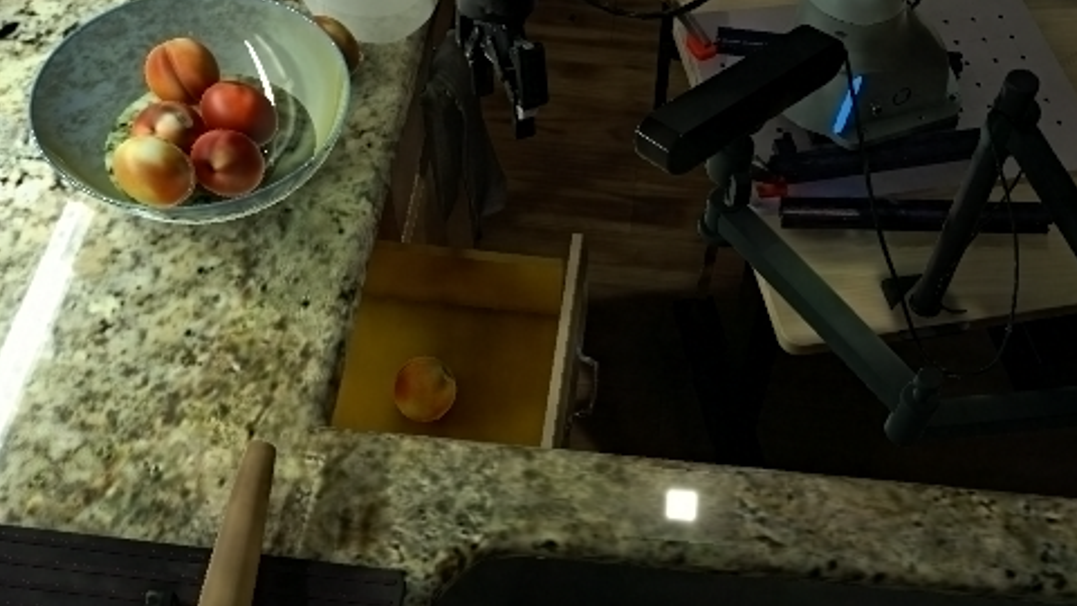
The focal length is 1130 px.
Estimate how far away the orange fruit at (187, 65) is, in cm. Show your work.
Real span ≈ 6.9 cm
Endpoints: (157, 96), (206, 47)
Span in pixels = sqrt((206 - 157)^2 + (96 - 47)^2) = 69 px
Depth = focal length * real span / span in pixels = 1130 * 6.9 / 69 = 113.0 cm
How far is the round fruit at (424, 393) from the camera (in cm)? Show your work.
Real span ≈ 6.8 cm
Endpoints: (424, 356), (424, 421)
Span in pixels = 421 - 356 = 65 px
Depth = focal length * real span / span in pixels = 1130 * 6.8 / 65 = 118.2 cm
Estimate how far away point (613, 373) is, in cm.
216.9
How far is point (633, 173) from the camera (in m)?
2.43
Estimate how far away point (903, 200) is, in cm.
123.6
